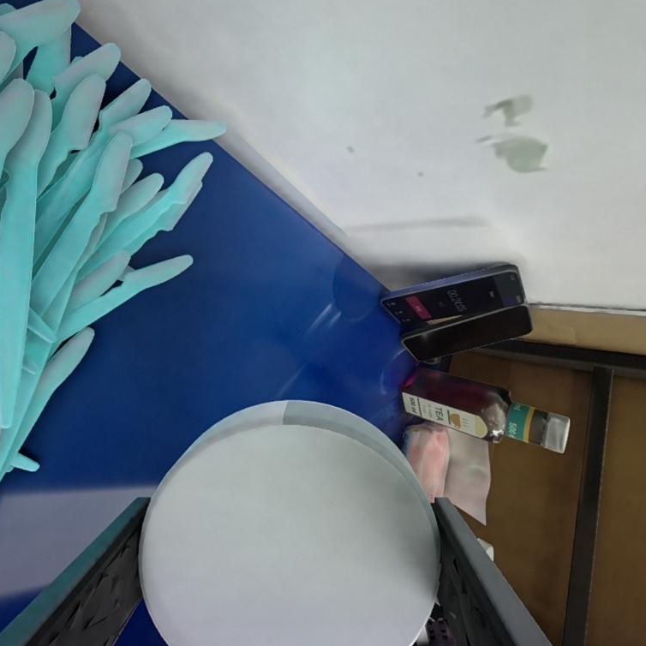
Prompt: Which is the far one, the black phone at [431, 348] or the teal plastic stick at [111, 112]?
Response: black phone

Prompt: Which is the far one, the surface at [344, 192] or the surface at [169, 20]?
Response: surface at [344, 192]

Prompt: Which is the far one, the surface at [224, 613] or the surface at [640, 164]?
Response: surface at [640, 164]

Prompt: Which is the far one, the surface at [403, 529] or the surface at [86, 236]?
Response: surface at [86, 236]

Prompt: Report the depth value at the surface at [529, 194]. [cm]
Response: 22

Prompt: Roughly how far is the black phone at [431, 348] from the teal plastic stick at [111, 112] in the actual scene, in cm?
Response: 42

